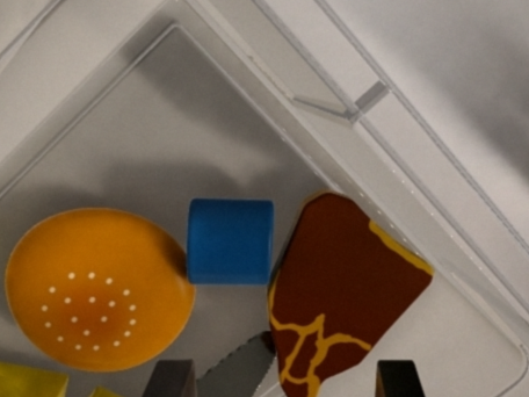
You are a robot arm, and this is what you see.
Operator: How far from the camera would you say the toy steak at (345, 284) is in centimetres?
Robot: About 19.5 centimeters from the camera.
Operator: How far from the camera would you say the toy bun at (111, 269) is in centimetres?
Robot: About 18.1 centimeters from the camera.
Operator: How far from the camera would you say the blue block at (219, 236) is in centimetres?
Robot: About 17.6 centimeters from the camera.
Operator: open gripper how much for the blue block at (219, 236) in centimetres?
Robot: 3.0 centimeters or so.
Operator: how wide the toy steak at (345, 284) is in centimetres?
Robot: About 6.3 centimeters across.
